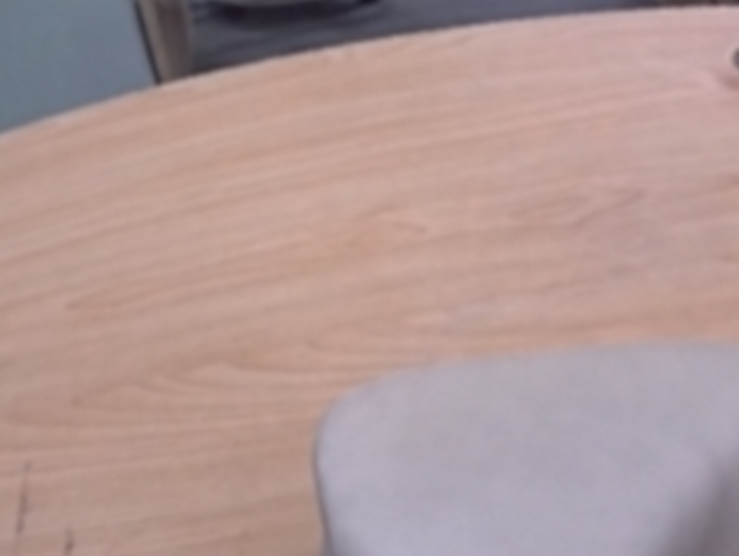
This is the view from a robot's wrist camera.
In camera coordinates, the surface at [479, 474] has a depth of 11 centimetres.
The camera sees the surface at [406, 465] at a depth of 12 centimetres.
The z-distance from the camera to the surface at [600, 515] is 10 centimetres.
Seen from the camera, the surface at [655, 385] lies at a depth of 14 centimetres.
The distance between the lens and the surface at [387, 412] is 14 centimetres.
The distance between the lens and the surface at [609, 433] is 12 centimetres.
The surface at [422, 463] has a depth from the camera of 12 centimetres.
